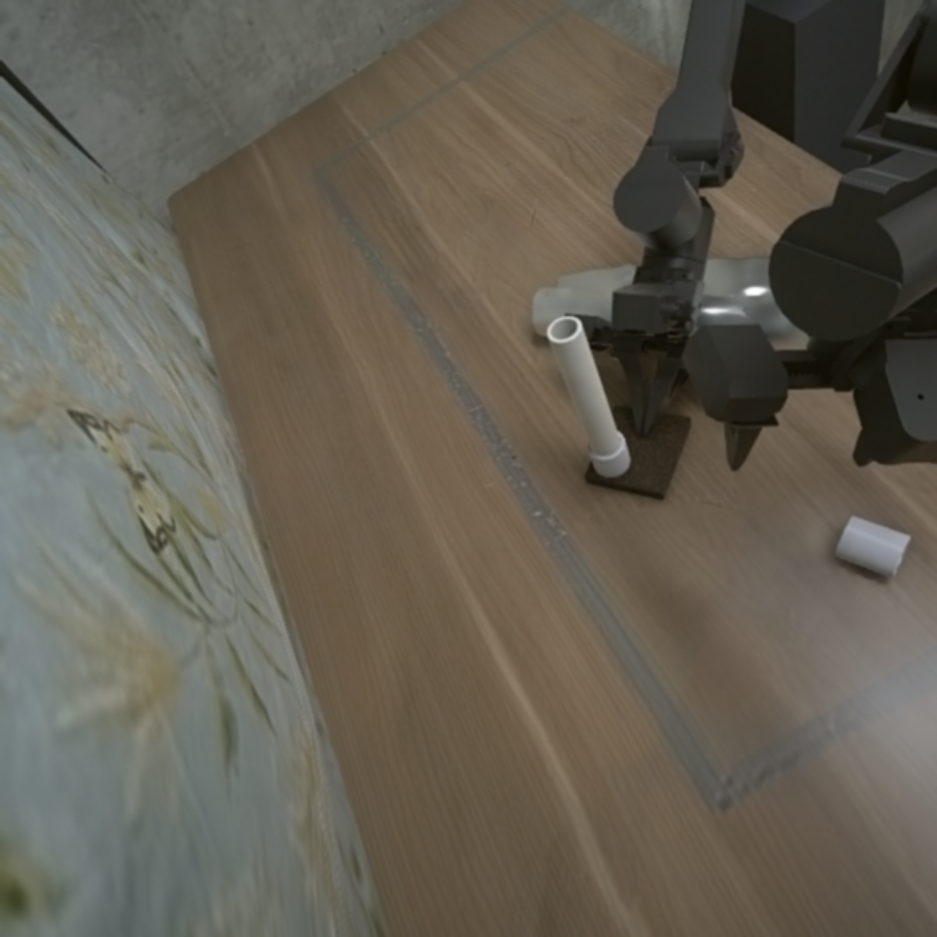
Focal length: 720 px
<question>Tell me how long the short white hollow cylinder at (887, 542) is, end to end.</question>
<answer>Approx. 0.052 m.</answer>
<question>How much is the width of the short white hollow cylinder at (887, 542)?</question>
<answer>Approx. 0.032 m.</answer>
<question>Which is closer to the camera if you compare the white tube at (576, 356) and the dark square block at (658, 457)?</question>
<answer>The white tube.</answer>
